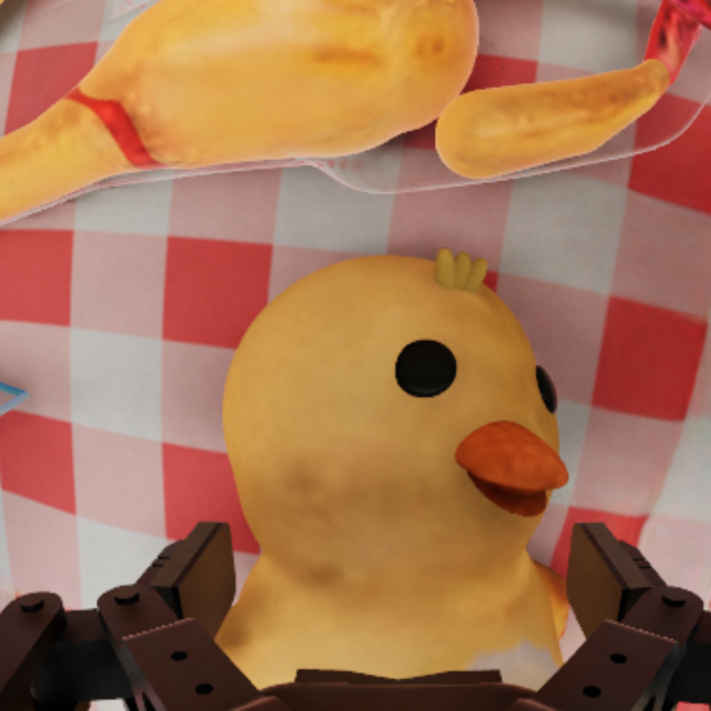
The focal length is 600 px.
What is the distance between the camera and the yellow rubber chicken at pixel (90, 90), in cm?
15.0 centimeters
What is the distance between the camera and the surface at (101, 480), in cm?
23.0 centimeters
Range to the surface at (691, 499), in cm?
21.3 centimeters
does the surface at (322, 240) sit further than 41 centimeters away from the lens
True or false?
false
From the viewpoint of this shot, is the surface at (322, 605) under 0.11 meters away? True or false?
false
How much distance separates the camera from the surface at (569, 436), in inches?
8.4 inches
